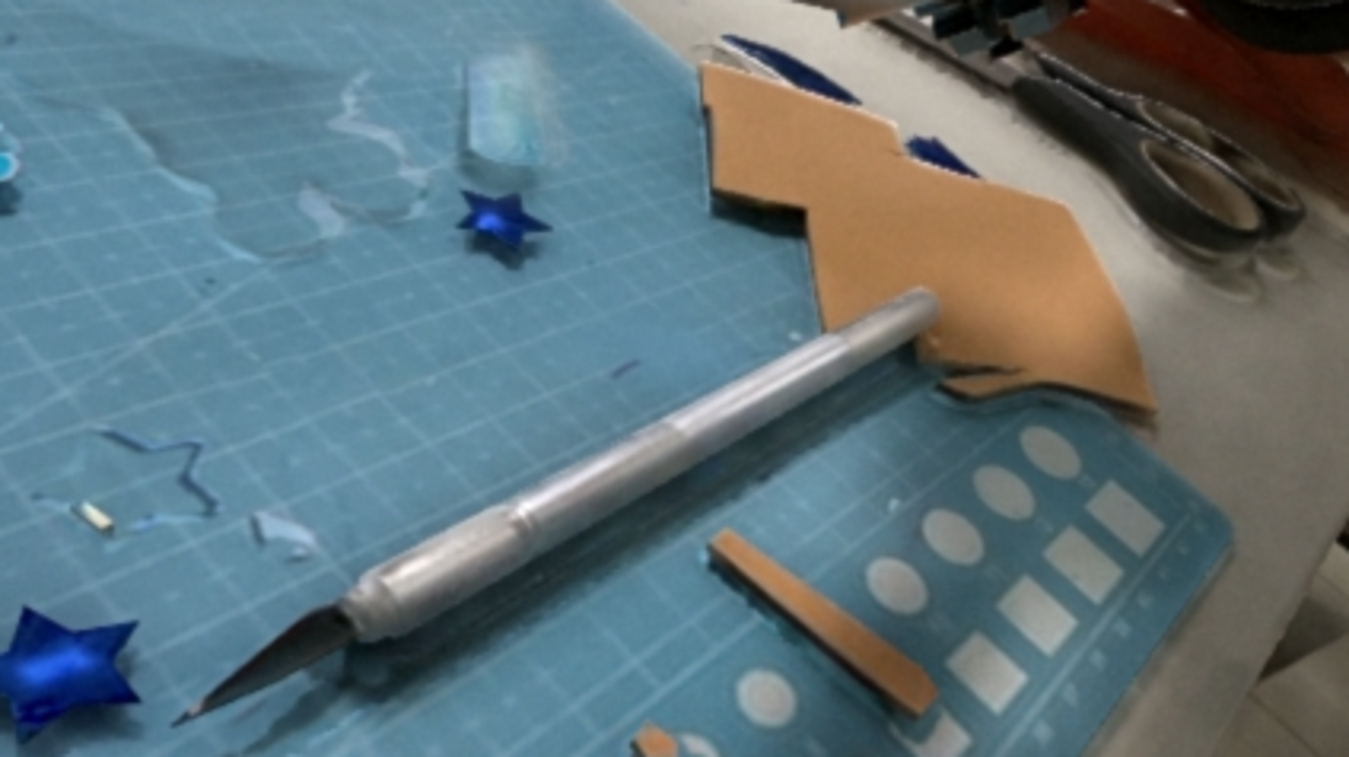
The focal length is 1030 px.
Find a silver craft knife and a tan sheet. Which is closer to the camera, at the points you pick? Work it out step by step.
Silver craft knife: pixel (440, 561), depth ≈ 11.2 cm
Tan sheet: pixel (768, 138), depth ≈ 21.7 cm
Depths: 11.2 < 21.7
Closer: silver craft knife
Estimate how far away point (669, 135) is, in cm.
21.1
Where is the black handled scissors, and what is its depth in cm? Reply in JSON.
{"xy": [1216, 192], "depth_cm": 29.9}
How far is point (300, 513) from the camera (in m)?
0.120
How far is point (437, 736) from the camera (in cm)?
10.9
